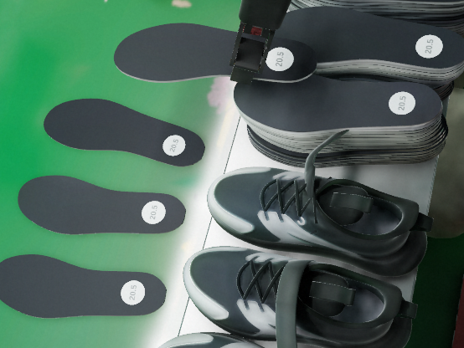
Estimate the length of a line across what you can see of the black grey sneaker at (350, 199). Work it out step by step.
True size ≈ 23.1 cm
Edges: (231, 171), (433, 219)
Size in the image = √((433 - 231)² + (219 - 171)²) = 208 px
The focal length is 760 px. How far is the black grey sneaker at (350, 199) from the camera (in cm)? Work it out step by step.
Distance from the camera = focal length × true size / size in the image = 760 × 23.1 / 208 = 84.4 cm
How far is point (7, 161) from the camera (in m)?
1.01
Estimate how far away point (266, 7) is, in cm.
66.3
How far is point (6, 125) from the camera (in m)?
1.03
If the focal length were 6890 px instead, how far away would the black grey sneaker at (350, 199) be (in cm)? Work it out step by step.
Distance from the camera = focal length × true size / size in the image = 6890 × 23.1 / 208 = 765.2 cm
